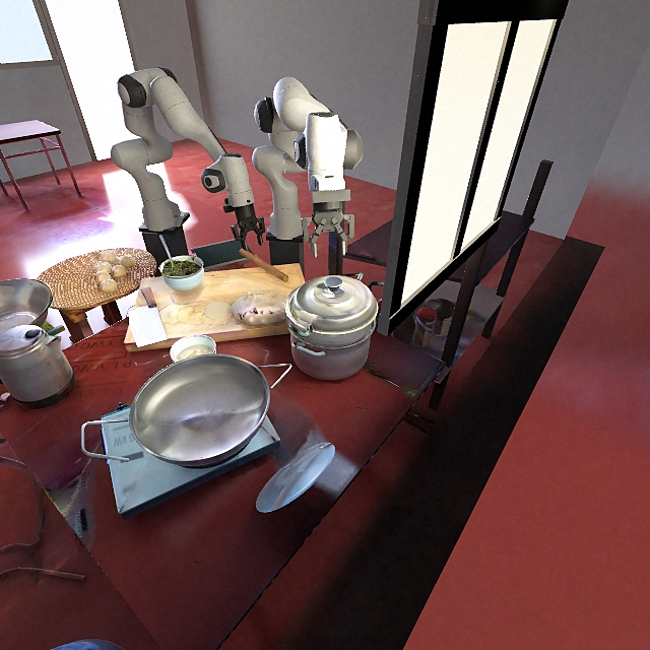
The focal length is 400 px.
| camera range to the metal kettle at 48,369 | 102 cm. |
| camera range to the silver metal pan at 225,401 | 98 cm. |
| the metal steamer pot at 348,337 distance from viewpoint | 106 cm. |
